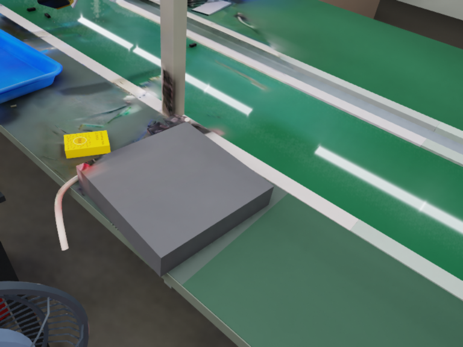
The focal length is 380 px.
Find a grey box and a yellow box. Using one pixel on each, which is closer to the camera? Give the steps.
Grey box: at (194, 199), depth ≈ 65.4 cm
Yellow box: at (83, 141), depth ≈ 78.5 cm
Depths: 65.4 < 78.5
Answer: grey box
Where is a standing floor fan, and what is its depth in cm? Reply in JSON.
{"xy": [73, 306], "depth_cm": 47.1}
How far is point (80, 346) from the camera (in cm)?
53.8
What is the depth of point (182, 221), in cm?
61.3
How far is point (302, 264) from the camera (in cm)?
63.6
